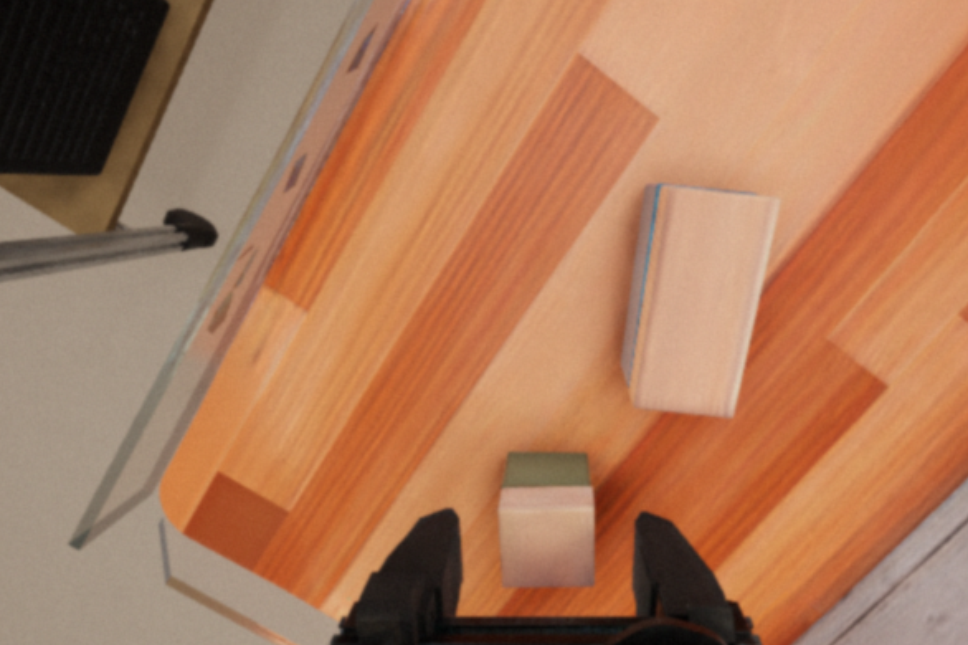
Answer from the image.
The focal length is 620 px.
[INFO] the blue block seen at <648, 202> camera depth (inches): 7.3
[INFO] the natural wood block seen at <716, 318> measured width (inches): 1.2
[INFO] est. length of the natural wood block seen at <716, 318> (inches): 2.3
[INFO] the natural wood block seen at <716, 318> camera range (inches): 6.6
